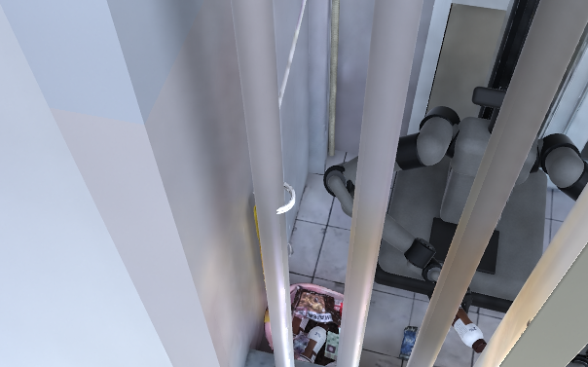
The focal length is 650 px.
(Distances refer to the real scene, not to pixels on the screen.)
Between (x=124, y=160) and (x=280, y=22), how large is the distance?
686 millimetres

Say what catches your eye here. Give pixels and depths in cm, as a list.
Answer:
- wafer wrapper (307, 301): 198.6 cm
- white brown bottle (464, 326): 173.7 cm
- ribbed hose (334, 84): 207.4 cm

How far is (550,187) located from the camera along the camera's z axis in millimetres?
2267

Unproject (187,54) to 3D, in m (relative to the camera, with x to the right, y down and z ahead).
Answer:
(-0.147, -0.179, 0.898)

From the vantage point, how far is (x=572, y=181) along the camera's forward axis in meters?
1.52

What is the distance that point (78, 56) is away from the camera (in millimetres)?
723

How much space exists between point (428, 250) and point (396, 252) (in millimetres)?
290

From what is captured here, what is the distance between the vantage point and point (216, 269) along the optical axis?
1280 millimetres

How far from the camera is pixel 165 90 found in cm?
84.5

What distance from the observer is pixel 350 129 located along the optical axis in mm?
2291

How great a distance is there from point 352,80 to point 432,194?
44.4cm

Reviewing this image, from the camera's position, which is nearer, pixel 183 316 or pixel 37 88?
pixel 183 316

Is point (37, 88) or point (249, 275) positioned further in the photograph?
point (37, 88)

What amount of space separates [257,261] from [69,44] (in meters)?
1.05

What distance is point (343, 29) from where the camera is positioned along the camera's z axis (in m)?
1.94

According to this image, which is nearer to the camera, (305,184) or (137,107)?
(137,107)

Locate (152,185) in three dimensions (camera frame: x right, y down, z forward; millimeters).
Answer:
(-197, 3, 907)

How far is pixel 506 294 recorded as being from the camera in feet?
6.16
